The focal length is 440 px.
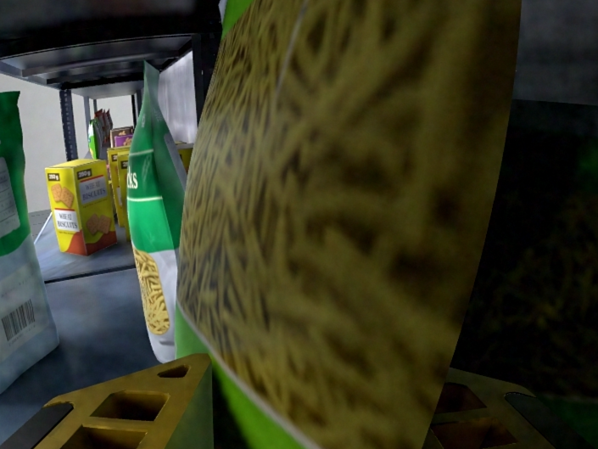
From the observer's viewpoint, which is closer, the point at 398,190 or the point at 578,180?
the point at 398,190

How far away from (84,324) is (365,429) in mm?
534

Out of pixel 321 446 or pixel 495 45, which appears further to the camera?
pixel 321 446

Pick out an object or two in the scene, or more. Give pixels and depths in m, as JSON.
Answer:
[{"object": "yellow snack box", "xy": [89, 207], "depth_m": 0.718}]

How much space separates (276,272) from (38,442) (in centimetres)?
4.3

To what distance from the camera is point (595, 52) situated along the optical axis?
16.4cm

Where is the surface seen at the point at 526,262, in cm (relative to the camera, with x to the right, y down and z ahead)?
(7.5, 1.2, 13.1)

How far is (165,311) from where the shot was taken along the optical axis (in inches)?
15.20

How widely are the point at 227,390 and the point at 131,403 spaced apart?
1.8cm

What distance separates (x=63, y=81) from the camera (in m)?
1.17

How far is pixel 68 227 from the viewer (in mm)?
719

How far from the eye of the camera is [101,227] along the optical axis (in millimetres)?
749

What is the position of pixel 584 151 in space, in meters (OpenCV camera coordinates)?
(0.088, -0.024, 0.114)

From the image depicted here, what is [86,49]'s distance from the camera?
731 mm

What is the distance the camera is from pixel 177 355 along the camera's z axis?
0.12 m

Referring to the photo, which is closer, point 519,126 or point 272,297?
point 272,297

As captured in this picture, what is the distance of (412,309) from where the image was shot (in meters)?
0.03

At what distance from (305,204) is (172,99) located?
5.138ft
